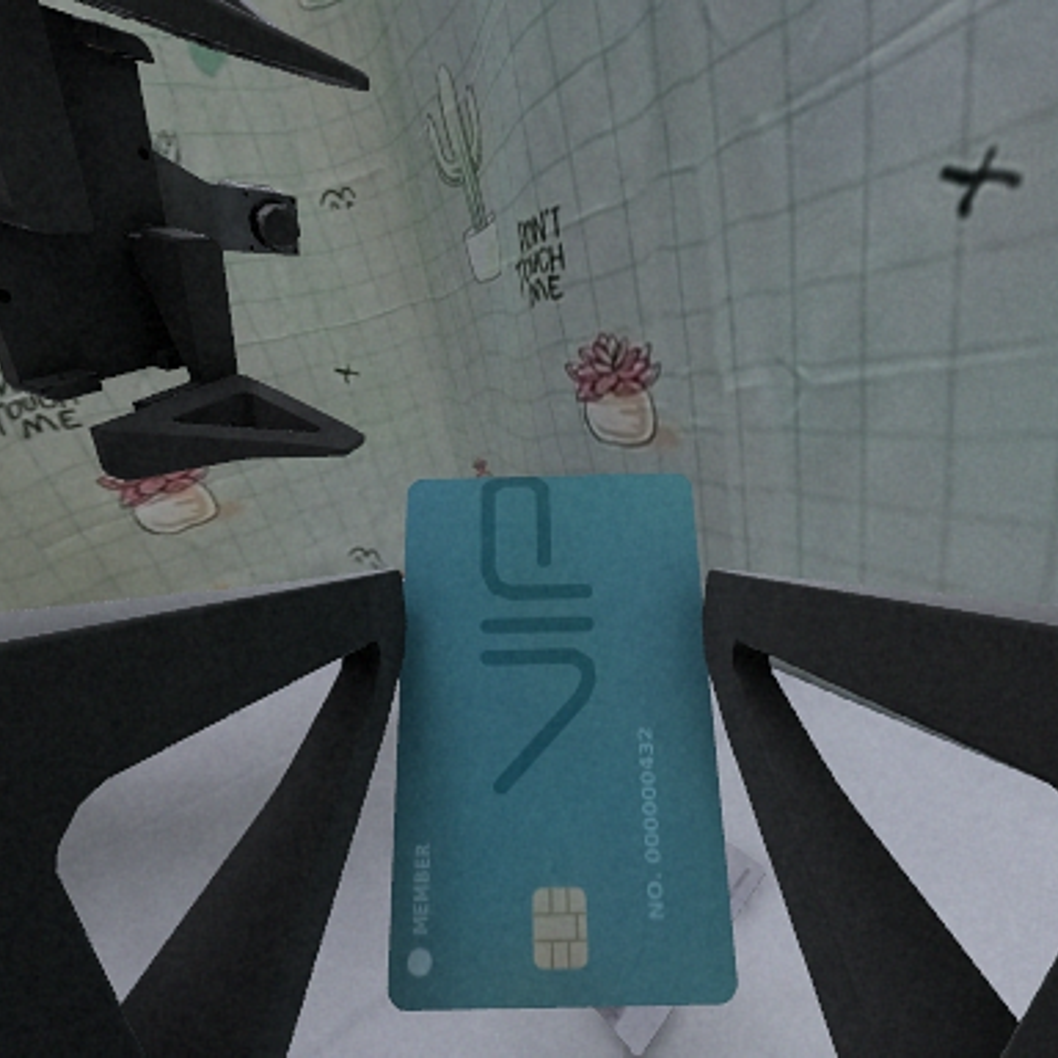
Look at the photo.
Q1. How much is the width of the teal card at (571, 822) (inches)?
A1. 2 in.

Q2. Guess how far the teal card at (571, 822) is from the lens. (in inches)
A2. 3 in.

